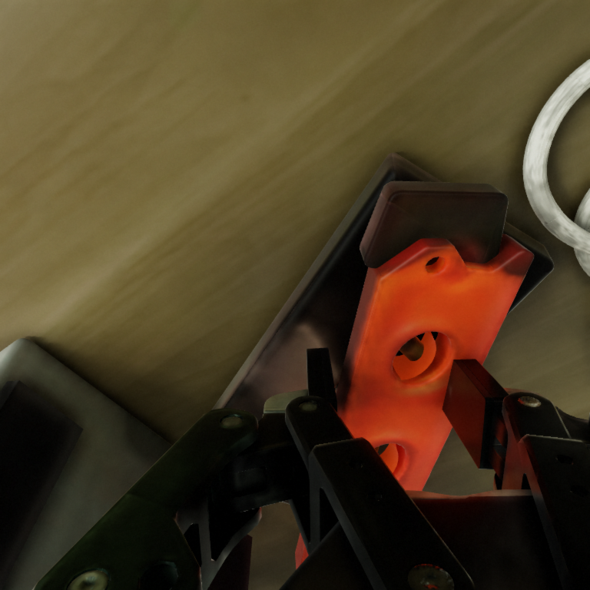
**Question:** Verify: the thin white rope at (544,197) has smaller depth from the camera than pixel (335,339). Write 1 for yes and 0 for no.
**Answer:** 1

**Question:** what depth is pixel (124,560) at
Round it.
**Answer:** roughly 3 inches

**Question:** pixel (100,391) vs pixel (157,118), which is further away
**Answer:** pixel (100,391)

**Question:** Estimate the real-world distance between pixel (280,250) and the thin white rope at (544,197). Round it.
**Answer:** roughly 3 inches

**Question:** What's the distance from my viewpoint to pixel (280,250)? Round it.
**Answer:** roughly 7 inches

